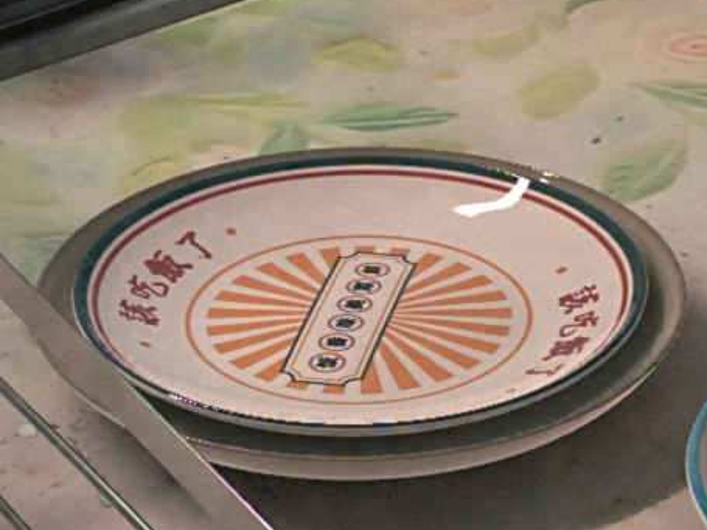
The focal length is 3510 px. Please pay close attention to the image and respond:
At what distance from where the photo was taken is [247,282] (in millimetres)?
1143

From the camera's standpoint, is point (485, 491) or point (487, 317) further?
point (487, 317)

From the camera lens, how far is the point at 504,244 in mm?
1156

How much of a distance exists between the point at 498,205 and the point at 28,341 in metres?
0.162

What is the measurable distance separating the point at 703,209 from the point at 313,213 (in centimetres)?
13.9

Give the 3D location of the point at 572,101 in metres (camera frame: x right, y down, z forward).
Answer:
(0.081, -0.060, 1.289)

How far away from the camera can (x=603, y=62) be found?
1.318 meters

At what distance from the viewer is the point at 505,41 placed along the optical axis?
4.391 ft

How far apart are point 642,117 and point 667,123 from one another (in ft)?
0.034

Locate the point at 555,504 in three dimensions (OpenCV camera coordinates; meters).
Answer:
(0.060, 0.071, 1.044)

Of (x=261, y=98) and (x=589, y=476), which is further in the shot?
(x=261, y=98)

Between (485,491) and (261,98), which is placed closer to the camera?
(485,491)

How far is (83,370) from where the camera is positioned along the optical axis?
910mm

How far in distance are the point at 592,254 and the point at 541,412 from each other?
0.277ft

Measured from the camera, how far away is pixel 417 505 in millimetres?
1045

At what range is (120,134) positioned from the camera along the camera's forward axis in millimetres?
1276

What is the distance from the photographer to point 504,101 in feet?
4.233

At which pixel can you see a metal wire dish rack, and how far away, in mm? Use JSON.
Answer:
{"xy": [160, 443], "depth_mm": 874}
